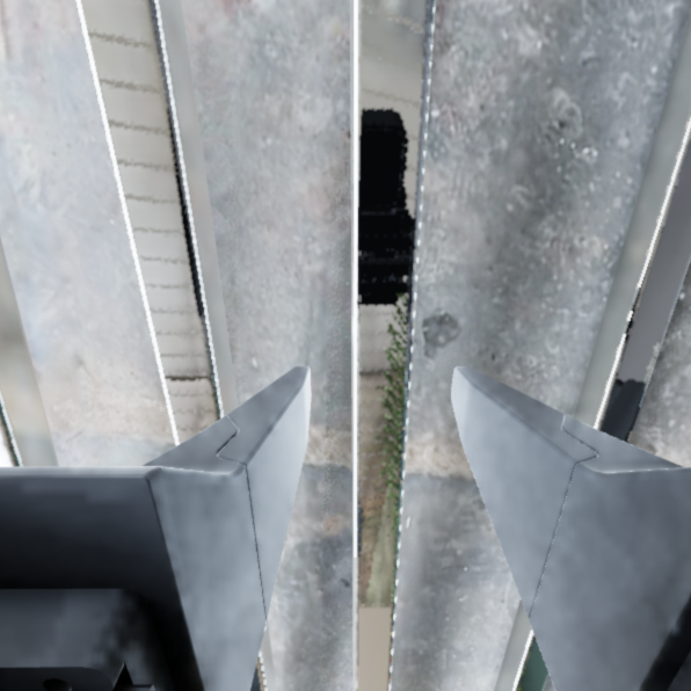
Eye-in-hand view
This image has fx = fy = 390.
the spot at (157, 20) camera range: 10.1 centimetres
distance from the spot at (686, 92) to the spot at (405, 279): 16.0 centimetres
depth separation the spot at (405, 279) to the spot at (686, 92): 3.9 centimetres
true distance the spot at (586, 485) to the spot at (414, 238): 8.4 centimetres
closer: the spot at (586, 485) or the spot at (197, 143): The spot at (586, 485)
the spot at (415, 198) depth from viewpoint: 11.6 centimetres
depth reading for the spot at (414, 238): 12.1 centimetres
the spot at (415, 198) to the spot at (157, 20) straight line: 8.2 centimetres
